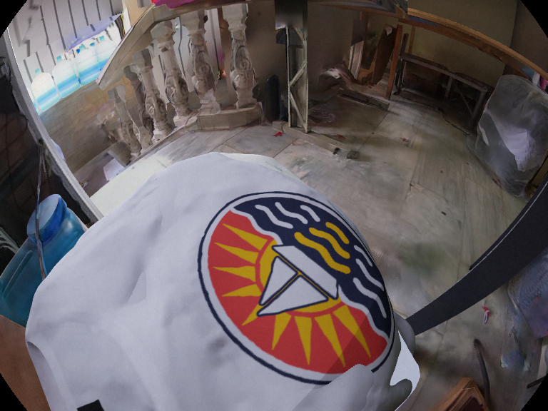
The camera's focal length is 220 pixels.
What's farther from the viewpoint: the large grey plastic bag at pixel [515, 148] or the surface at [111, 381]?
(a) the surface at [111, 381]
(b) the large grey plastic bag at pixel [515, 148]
(b)
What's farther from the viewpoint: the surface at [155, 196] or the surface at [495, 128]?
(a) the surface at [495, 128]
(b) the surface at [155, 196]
(a)
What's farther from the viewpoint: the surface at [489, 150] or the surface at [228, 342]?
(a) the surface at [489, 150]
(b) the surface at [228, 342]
(a)
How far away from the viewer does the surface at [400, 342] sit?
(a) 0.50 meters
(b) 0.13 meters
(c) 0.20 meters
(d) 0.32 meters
(b)
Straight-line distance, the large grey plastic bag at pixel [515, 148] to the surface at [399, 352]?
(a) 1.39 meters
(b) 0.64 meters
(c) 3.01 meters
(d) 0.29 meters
(a)
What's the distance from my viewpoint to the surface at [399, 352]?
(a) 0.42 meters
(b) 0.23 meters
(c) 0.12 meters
(c)
